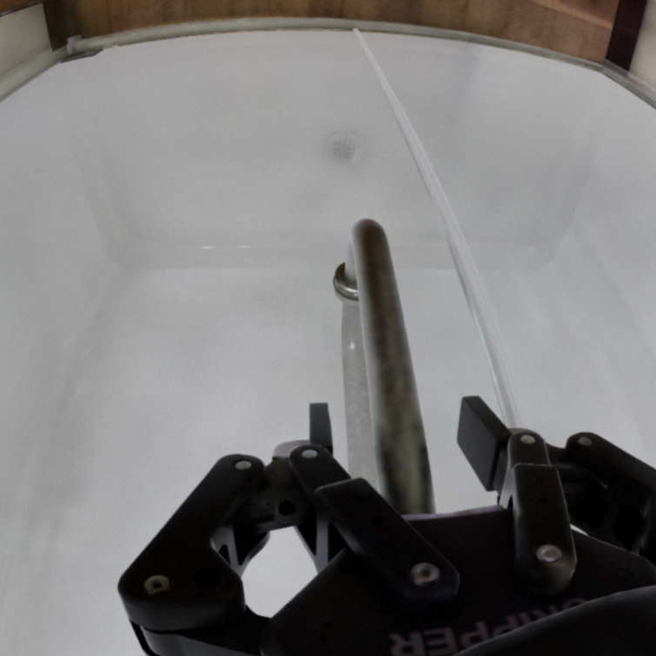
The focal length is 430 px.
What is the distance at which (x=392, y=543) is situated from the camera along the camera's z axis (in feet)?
0.247

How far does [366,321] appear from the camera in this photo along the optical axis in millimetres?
182

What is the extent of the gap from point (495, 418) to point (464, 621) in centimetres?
9.0

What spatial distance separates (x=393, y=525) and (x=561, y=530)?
35 millimetres

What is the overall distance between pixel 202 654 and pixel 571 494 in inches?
4.45

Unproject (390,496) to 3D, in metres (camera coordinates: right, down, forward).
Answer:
(0.020, 0.055, 0.132)

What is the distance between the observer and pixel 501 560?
0.248 feet

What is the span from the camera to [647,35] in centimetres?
71.6

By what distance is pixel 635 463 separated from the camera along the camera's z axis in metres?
0.098

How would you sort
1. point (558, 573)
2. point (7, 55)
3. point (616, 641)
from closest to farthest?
1. point (616, 641)
2. point (558, 573)
3. point (7, 55)

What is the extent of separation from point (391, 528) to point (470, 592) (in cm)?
2.1

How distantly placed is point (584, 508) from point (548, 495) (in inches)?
1.89

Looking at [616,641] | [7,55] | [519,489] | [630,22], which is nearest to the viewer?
[616,641]

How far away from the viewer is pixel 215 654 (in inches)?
2.46

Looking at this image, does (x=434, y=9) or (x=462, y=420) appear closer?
(x=462, y=420)

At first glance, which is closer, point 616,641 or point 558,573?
point 616,641

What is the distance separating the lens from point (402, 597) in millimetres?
64

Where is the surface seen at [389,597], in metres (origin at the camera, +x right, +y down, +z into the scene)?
(0.011, 0.049, 0.067)

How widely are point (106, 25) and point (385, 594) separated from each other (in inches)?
50.93

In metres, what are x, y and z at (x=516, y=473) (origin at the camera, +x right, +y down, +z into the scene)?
(0.047, 0.037, 0.097)

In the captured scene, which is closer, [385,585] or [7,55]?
[385,585]

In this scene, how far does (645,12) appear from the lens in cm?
69.2

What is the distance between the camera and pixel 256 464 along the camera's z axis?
112 mm
